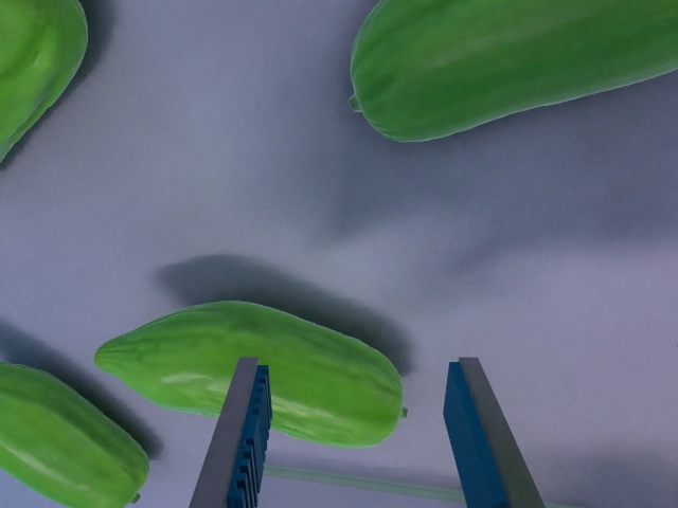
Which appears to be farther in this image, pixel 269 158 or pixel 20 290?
pixel 20 290

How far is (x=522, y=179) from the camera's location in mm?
183

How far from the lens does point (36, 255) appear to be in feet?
0.83

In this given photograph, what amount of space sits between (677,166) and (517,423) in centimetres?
13.8

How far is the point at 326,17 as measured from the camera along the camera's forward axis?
171mm

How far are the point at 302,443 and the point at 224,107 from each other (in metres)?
0.19

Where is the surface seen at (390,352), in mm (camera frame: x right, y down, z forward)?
(25, 48, 236)

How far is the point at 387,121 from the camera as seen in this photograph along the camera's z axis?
14.3 centimetres

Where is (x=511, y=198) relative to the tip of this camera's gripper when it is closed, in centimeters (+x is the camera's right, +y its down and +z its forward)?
(6.1, -6.3, 3.8)

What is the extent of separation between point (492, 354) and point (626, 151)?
10.3 centimetres

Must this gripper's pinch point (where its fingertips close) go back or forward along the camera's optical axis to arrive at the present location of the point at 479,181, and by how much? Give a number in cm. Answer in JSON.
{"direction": "forward", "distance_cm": 3.7}

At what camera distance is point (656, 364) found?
0.686 feet

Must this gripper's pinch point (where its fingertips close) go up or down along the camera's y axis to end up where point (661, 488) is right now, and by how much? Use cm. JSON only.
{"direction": "down", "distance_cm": 7.6}

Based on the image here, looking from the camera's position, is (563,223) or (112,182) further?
(112,182)

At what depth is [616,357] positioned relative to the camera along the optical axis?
0.21m

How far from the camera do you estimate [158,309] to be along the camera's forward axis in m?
0.25

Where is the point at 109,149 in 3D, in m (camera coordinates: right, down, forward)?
(-0.101, -0.046, 0.214)

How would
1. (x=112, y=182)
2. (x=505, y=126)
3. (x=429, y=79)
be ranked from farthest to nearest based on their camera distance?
1. (x=112, y=182)
2. (x=505, y=126)
3. (x=429, y=79)

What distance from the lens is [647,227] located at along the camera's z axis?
182mm

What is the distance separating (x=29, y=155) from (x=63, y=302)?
8.3 centimetres

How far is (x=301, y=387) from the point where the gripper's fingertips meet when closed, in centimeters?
5.1

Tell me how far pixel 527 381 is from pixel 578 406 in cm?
2.8

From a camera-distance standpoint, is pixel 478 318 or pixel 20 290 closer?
pixel 478 318

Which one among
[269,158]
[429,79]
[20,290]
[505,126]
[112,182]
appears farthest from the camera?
[20,290]

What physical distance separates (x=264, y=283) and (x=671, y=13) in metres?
0.18

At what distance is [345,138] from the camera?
190 mm

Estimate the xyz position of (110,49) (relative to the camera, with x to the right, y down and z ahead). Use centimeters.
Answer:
(-9.1, -8.1, 19.2)
